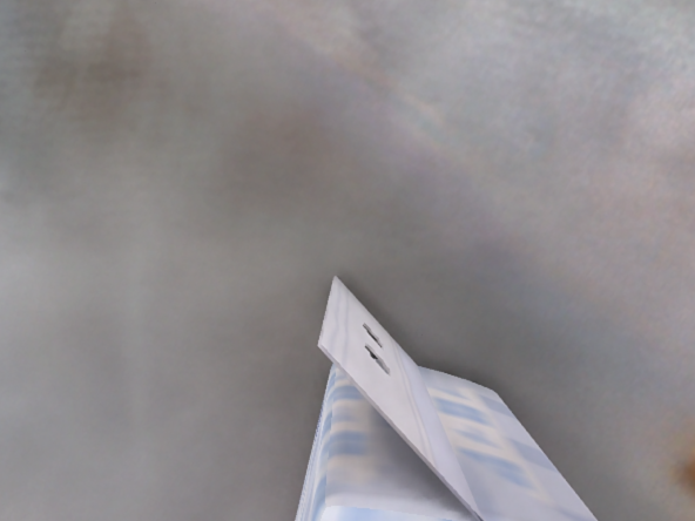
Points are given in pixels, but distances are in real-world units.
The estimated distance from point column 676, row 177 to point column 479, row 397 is 14.6 centimetres.
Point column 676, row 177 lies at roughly 30.5 centimetres from the camera.
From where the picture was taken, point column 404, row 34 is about 30.0 centimetres away.
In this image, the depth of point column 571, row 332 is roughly 31.2 centimetres.
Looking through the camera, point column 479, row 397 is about 28.3 centimetres away.
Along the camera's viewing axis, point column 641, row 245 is 30.8 centimetres out.
